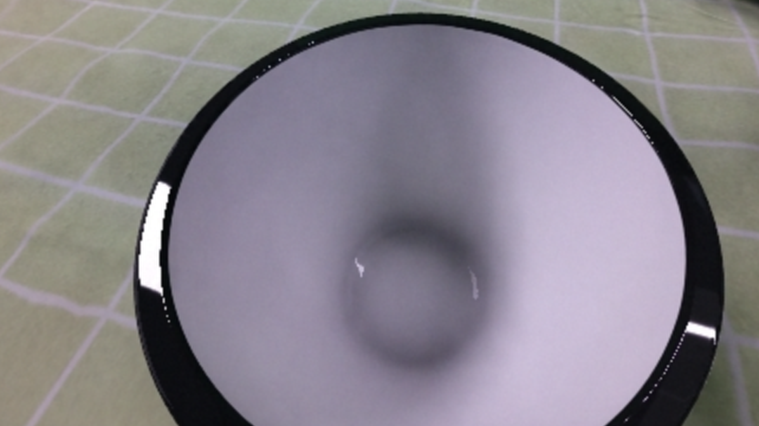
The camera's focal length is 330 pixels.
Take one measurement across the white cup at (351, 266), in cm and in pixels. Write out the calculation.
Real size ≈ 7.0 cm
Endpoints: (133, 266), (724, 266)
Size in pixels = 724 - 133 = 591 px
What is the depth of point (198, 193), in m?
0.051
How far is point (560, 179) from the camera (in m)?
0.070
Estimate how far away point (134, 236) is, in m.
0.123
